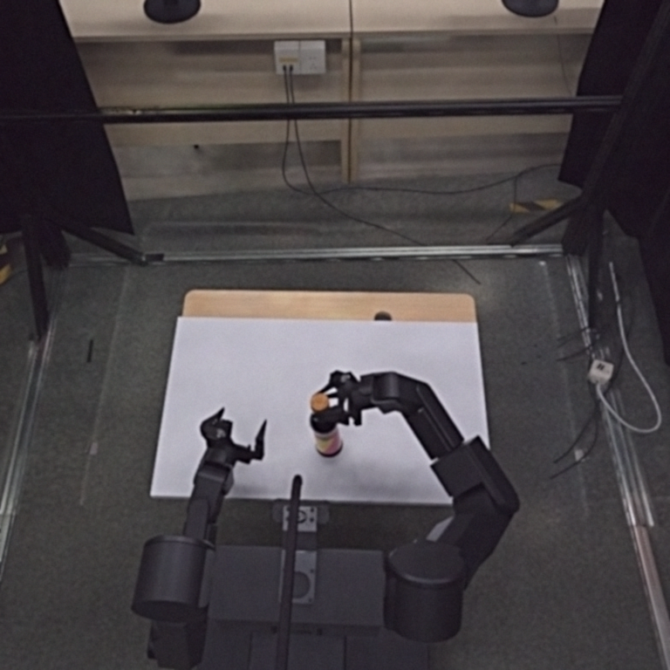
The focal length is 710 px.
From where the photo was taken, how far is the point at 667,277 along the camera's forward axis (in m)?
2.514

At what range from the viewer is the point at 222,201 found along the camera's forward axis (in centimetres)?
297.8

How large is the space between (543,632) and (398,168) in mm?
1907

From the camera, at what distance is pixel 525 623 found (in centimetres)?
212.2

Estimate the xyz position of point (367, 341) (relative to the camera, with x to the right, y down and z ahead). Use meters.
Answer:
(0.086, 0.017, 1.855)

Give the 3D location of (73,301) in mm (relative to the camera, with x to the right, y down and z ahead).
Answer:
(-1007, -129, 2722)

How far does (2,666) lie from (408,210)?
215.2cm

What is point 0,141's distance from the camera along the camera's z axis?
2205mm

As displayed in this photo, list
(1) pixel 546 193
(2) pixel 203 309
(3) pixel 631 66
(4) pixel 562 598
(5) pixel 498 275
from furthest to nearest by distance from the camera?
(1) pixel 546 193, (5) pixel 498 275, (3) pixel 631 66, (4) pixel 562 598, (2) pixel 203 309

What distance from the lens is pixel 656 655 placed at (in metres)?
2.075

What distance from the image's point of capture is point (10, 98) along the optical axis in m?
2.296

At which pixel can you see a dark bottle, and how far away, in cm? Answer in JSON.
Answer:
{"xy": [334, 442], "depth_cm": 161.2}

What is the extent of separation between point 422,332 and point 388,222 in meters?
1.144

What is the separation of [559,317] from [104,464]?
5.672 feet

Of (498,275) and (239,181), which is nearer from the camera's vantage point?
(498,275)

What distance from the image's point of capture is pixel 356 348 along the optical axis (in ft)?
6.052

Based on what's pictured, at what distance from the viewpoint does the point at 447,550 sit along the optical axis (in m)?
1.139

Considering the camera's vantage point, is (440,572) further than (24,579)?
No
